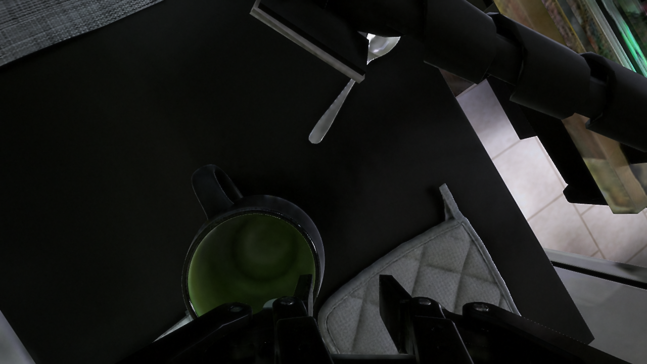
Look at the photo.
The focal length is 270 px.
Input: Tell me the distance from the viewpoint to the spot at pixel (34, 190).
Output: Roughly 10.0 inches.
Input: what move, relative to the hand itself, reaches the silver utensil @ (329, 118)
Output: 0.2 inches to the left, 5.3 inches up, 5.6 inches forward.
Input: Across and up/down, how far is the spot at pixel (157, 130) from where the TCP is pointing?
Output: 7.0 inches to the left, 4.6 inches up.
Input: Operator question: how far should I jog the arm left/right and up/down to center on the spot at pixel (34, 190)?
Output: 11.0 inches to the left, 2.2 inches up.
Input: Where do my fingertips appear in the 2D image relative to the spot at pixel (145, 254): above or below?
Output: Below.
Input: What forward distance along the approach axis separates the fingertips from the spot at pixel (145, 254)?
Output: Roughly 4.6 inches.
